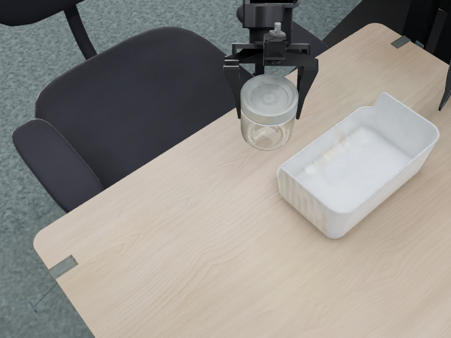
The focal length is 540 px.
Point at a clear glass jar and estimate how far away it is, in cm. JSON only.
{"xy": [275, 135], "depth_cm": 73.9}
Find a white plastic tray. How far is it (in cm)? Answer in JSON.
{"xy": [360, 161], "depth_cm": 90.6}
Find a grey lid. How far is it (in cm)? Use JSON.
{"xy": [273, 104], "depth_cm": 72.8}
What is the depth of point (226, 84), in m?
1.255
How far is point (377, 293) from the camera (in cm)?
76.8
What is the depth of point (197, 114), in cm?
120.1
